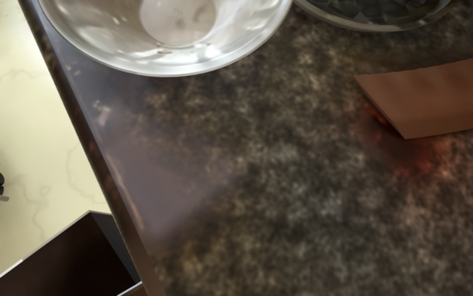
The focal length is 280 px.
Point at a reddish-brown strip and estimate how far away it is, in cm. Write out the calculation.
Location: (429, 104)
Edges: (413, 70), (422, 136)
Span in pixels = √((422 - 413)² + (136 - 70)²) = 67 px
Actual span ≈ 7.7 cm
Distance = focal length · actual span / span in pixels = 280 · 7.7 / 67 = 32.2 cm
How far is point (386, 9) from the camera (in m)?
0.344
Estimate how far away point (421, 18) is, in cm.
35.8
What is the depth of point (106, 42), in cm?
26.9
